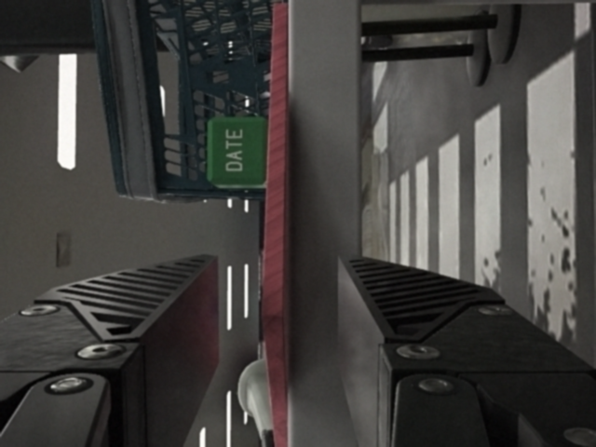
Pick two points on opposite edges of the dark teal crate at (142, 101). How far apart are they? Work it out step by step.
Actual size ~ 14.0 cm
Edges: (102, 101), (267, 101)
Apparent size = 267 - 102 = 165 px
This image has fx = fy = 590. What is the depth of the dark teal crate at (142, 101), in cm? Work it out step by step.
Depth = focal length * actual size / apparent size = 590 * 14.0 / 165 = 50.1 cm
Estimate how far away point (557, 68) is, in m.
1.885
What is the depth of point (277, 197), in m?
0.153
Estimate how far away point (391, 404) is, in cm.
6.7
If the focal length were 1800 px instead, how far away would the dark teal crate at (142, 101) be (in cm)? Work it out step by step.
Depth = focal length * actual size / apparent size = 1800 * 14.0 / 165 = 152.7 cm
